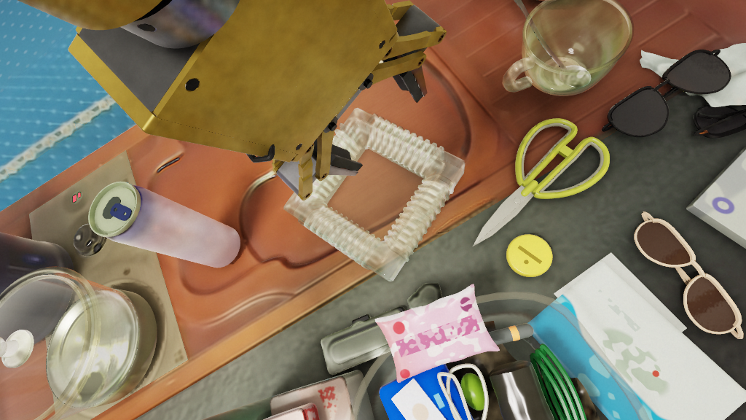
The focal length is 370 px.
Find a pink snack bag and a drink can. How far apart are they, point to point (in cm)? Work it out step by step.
Pink snack bag: pixel (410, 349), depth ~ 32.7 cm
Drink can: pixel (140, 217), depth ~ 34.5 cm
Offset across the image ~ 27.8 cm
Depth offset = 34.5 - 32.7 = 1.8 cm
Distance = sqrt(offset across the image**2 + depth offset**2) = sqrt(27.8**2 + 1.8**2) = 27.9 cm
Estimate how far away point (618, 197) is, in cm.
41.1
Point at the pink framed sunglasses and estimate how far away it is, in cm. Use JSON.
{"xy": [660, 250], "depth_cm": 37.1}
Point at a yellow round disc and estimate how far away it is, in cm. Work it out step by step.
Pixel: (535, 255)
Opposite edges: (514, 270), (544, 240)
Span in pixels = sqrt((544 - 514)**2 + (270 - 240)**2) = 42 px
Actual span ~ 4.7 cm
Depth = focal length * actual span / span in pixels = 370 * 4.7 / 42 = 41.4 cm
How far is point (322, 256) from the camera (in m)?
0.47
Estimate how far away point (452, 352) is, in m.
0.32
